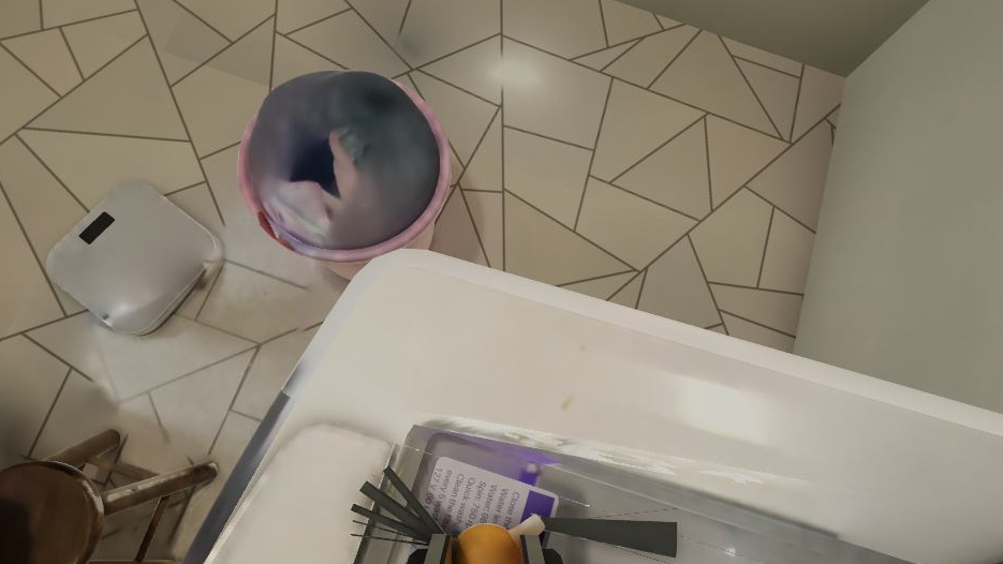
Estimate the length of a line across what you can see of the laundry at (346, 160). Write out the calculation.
True size ~ 33.2 cm
Opposite edges: (248, 160), (439, 160)
Size in the image = 439 - 248 = 191 px
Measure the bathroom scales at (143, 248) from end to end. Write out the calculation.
True size ~ 29.8 cm
Opposite edges: (87, 308), (181, 209)
Size in the image = sqrt((181 - 87)**2 + (308 - 209)**2) = 137 px
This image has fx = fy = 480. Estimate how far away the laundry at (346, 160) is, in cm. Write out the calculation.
Distance from the camera = focal length * true size / size in the image = 480 * 33.2 / 191 = 83.4 cm
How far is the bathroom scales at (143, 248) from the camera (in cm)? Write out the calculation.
Distance from the camera = focal length * true size / size in the image = 480 * 29.8 / 137 = 104.4 cm
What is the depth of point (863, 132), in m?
1.20
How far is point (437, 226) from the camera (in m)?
1.19
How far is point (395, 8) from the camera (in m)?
1.30
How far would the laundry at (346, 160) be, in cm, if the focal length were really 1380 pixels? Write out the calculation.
Distance from the camera = focal length * true size / size in the image = 1380 * 33.2 / 191 = 239.9 cm
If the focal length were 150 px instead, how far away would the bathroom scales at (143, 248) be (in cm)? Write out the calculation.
Distance from the camera = focal length * true size / size in the image = 150 * 29.8 / 137 = 32.6 cm
